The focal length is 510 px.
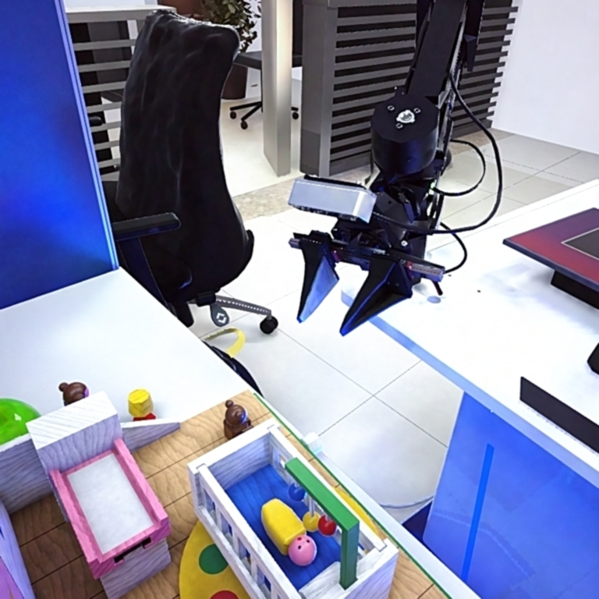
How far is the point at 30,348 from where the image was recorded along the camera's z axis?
1.906 ft

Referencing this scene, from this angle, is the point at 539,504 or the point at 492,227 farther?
the point at 492,227

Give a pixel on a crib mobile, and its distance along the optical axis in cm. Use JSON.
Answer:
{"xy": [295, 470], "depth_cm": 25.4}

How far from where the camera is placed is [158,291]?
3.689 ft

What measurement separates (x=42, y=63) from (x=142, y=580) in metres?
0.530

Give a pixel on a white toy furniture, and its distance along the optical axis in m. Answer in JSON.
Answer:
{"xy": [85, 420], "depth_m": 0.323}

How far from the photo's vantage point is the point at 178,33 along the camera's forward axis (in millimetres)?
1203

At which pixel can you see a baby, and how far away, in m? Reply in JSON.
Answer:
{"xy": [301, 554], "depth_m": 0.282}

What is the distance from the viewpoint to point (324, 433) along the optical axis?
1433 mm

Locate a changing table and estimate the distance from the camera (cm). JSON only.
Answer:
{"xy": [118, 506], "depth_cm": 30.5}

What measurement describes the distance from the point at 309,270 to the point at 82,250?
357mm

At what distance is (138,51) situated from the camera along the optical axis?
1380mm

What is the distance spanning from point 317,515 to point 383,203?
1.034 ft

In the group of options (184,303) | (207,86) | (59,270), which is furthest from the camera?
(184,303)

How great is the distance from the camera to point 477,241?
82.7 cm

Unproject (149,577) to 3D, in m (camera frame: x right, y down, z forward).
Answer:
(-0.094, 0.174, 0.317)

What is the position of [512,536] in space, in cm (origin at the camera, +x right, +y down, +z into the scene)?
(33.5, 37.3, 79.4)

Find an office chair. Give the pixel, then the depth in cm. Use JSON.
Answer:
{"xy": [174, 129], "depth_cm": 121.1}

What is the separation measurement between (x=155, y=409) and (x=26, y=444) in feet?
0.587

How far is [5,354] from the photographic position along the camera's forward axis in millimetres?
571

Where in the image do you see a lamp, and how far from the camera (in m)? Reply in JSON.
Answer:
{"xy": [140, 410], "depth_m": 0.468}

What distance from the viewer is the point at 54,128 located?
0.591 m

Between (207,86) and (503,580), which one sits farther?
(207,86)
